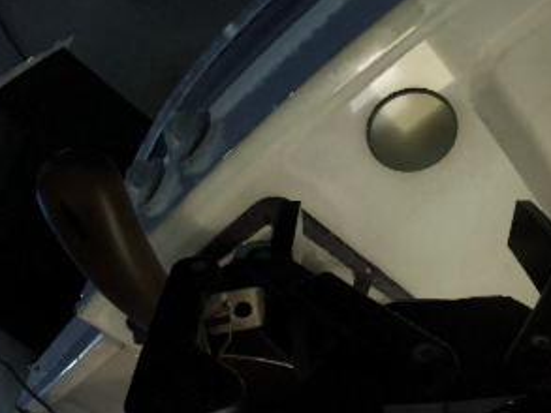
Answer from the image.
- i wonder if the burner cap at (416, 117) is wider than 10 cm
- nope
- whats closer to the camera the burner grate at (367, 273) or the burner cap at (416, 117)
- the burner cap
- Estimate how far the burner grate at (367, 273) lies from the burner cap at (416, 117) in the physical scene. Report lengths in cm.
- 15.1 cm
